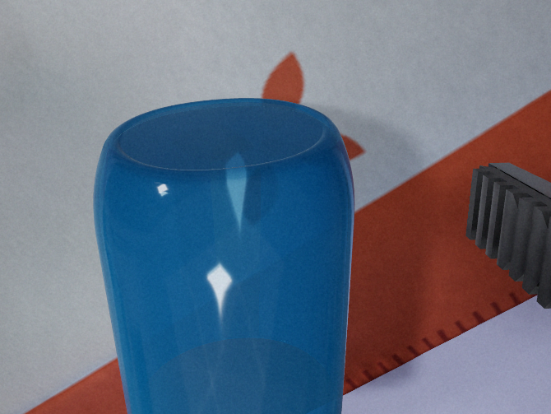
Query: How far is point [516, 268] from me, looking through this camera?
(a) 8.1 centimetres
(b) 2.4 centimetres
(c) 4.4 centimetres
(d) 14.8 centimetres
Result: (a) 8.1 centimetres
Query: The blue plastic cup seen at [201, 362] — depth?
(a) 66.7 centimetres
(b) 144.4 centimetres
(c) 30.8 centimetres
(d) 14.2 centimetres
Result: (d) 14.2 centimetres
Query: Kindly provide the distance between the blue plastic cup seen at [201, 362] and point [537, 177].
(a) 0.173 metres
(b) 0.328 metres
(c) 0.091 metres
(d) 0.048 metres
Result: (c) 0.091 metres
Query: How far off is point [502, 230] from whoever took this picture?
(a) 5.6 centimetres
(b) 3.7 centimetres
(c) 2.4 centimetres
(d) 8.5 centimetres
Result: (d) 8.5 centimetres
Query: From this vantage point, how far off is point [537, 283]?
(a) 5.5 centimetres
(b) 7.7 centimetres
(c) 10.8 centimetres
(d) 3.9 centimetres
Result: (b) 7.7 centimetres
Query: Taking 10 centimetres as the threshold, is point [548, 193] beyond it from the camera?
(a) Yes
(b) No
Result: (b) No
